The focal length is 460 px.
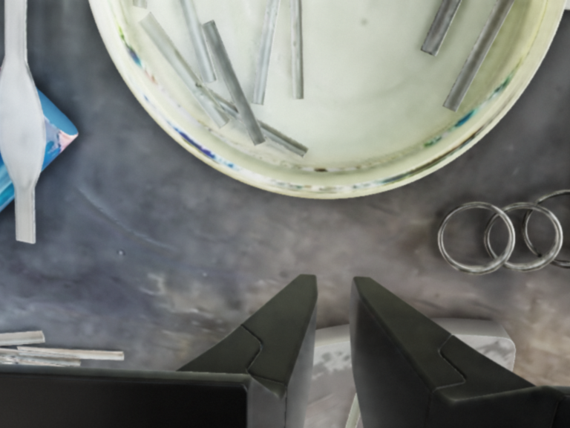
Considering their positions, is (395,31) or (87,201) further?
(87,201)

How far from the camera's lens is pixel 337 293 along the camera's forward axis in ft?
0.477

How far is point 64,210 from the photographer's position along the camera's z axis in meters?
0.141

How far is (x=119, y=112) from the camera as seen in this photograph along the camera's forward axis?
130 mm

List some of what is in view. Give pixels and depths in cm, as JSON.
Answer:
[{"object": "silver strip", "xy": [294, 28], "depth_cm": 11.6}, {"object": "round shallow container", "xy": [361, 61], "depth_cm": 11.9}, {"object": "flat strip", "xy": [30, 358], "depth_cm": 15.8}]

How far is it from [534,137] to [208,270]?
0.103m

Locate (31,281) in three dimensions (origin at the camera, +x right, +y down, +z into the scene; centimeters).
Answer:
(-7.8, 2.1, 15.0)

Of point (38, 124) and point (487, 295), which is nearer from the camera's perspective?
point (38, 124)

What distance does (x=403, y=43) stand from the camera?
4.59 inches

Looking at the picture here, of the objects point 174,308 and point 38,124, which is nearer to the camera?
point 38,124

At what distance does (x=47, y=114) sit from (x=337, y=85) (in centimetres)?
7.5

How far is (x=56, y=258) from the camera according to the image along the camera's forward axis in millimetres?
146

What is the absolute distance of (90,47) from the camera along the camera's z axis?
125mm

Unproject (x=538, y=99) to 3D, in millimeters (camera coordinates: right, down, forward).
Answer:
(69, -31, 122)

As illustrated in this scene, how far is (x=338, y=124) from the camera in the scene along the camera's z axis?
125 mm

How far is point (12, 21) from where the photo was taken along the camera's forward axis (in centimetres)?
11.3

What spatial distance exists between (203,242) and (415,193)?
0.065m

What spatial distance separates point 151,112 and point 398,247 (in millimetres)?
79
